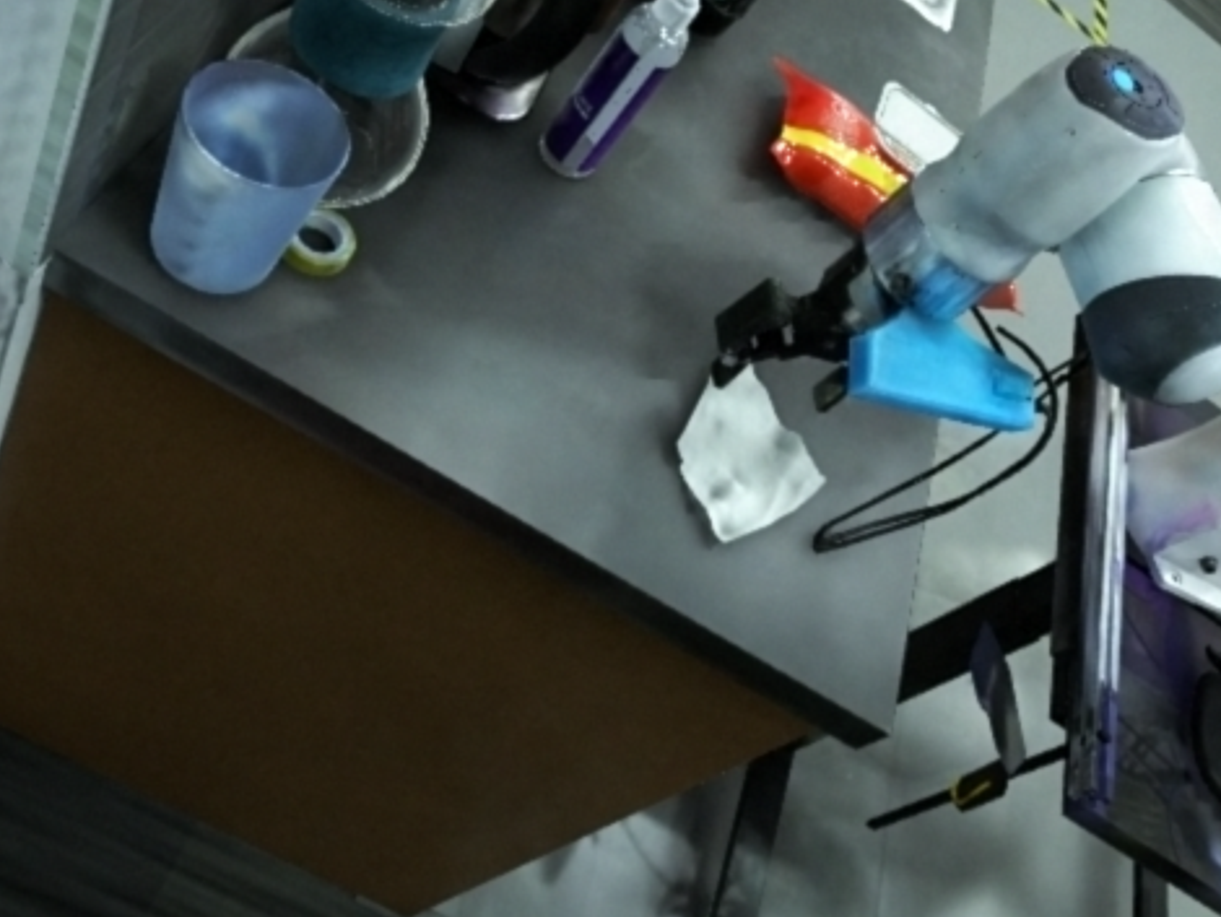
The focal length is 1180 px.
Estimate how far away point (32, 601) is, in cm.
103.1
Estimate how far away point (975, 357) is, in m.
0.725
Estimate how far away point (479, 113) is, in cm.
88.5
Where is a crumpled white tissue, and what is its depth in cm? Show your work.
Position in the image: (754, 461)
Edge pixels: (701, 397), (773, 520)
Apparent span = √((773 - 701)² + (520 - 397)²) = 143 px
True span ≈ 10.1 cm
Distance from the camera = focal length × true span / apparent span = 1180 × 10.1 / 143 = 83.3 cm
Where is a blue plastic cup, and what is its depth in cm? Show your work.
Position in the image: (229, 216)
Edge pixels: (223, 293), (280, 65)
Apparent span = √((280 - 223)² + (293 - 65)²) = 235 px
True span ≈ 13.7 cm
Distance from the camera = focal length × true span / apparent span = 1180 × 13.7 / 235 = 68.8 cm
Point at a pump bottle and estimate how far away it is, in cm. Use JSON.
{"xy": [596, 102], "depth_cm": 85.4}
